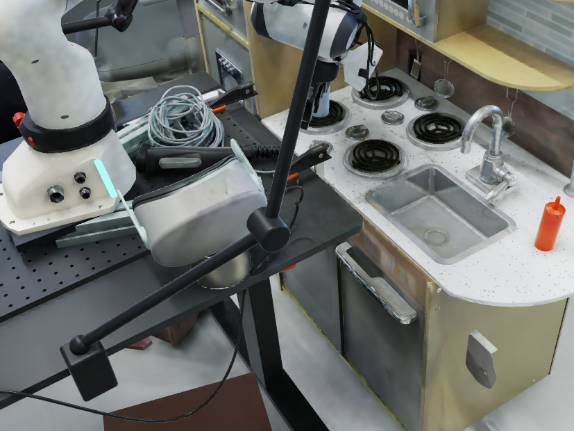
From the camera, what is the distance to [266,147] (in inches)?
52.38

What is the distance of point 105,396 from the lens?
1.808 m

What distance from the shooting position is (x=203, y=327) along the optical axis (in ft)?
6.394

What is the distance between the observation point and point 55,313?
1.069 meters

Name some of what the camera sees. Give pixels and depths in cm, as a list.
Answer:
- red squeeze bottle (552, 224): 122.9 cm
- sink (450, 235): 142.4 cm

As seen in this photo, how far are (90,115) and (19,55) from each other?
0.506 ft

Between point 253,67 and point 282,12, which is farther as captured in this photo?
point 253,67

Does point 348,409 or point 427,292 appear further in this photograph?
point 348,409

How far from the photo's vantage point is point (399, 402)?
1.612 meters

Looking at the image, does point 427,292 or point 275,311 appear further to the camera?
point 275,311

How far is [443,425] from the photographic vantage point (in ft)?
5.192

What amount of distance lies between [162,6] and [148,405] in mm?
1402

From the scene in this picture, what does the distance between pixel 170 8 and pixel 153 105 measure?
106.8 centimetres

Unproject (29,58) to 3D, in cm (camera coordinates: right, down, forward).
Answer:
(-33.5, -20.5, 96.5)

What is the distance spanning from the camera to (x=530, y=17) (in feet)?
4.288

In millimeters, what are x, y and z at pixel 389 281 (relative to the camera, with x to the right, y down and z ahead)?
(199, 127, 1414)

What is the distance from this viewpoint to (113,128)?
113.8 centimetres

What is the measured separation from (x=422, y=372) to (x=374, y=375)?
0.894ft
